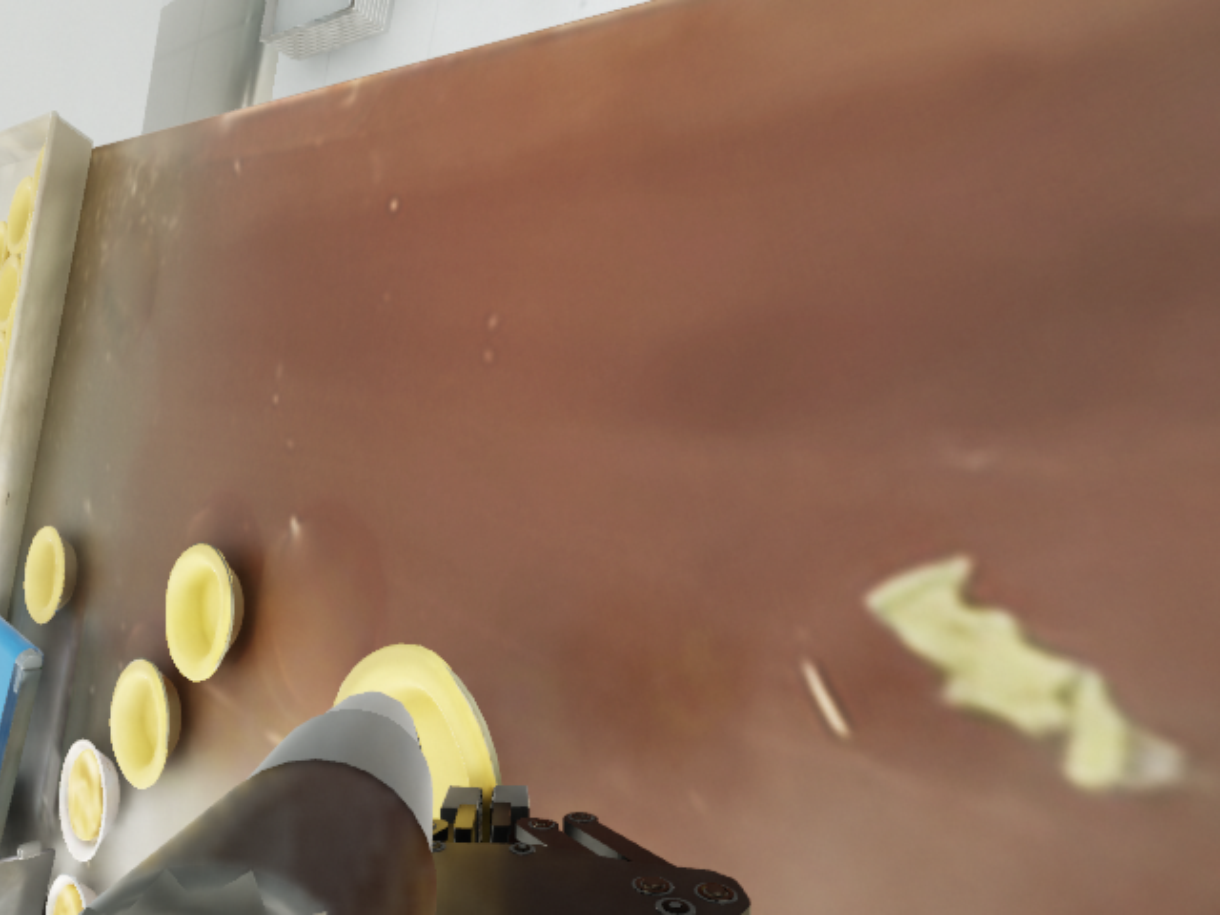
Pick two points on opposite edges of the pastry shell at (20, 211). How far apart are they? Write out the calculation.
Physical span ~ 7.7 cm
Opposite edges: (12, 255), (28, 175)
Span in pixels = sqrt((28 - 12)**2 + (255 - 175)**2) = 82 px
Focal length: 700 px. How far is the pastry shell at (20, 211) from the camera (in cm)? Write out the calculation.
Distance from the camera = focal length * physical span / span in pixels = 700 * 7.7 / 82 = 65.7 cm
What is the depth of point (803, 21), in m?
0.221
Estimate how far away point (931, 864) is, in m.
0.178
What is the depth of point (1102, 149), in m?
0.171
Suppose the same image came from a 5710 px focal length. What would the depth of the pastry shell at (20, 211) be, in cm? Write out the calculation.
Distance from the camera = focal length * physical span / span in pixels = 5710 * 7.7 / 82 = 536.2 cm
